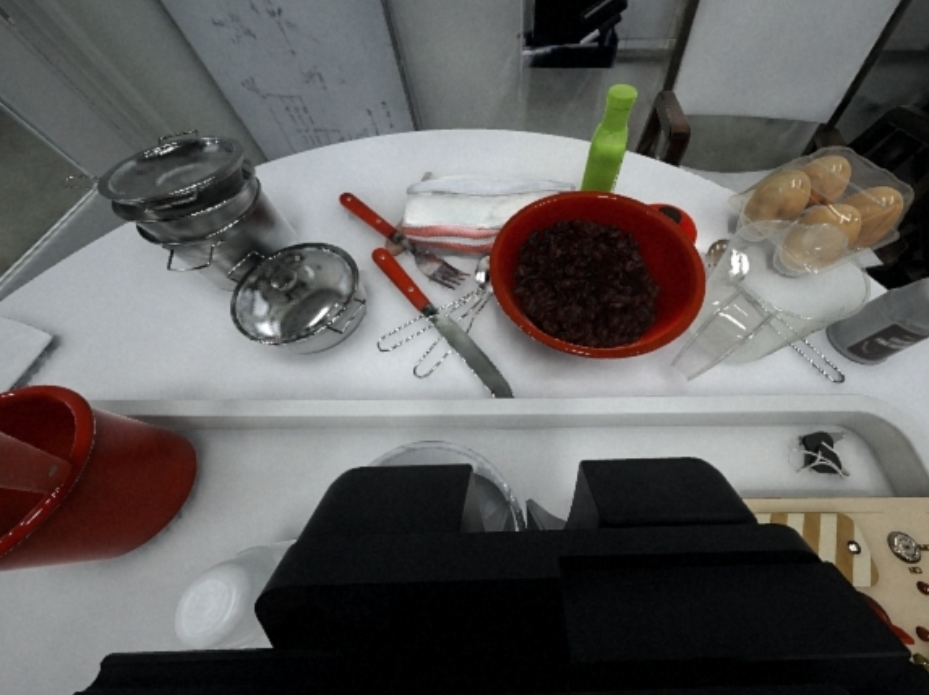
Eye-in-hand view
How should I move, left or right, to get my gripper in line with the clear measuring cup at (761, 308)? right
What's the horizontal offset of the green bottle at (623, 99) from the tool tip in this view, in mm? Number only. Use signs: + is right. +86
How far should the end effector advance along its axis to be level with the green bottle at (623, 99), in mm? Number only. 193
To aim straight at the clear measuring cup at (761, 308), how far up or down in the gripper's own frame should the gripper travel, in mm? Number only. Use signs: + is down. -64
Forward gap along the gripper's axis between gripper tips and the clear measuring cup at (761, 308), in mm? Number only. 85
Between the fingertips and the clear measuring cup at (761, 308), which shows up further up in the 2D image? the clear measuring cup at (761, 308)
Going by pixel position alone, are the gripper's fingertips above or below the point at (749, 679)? above
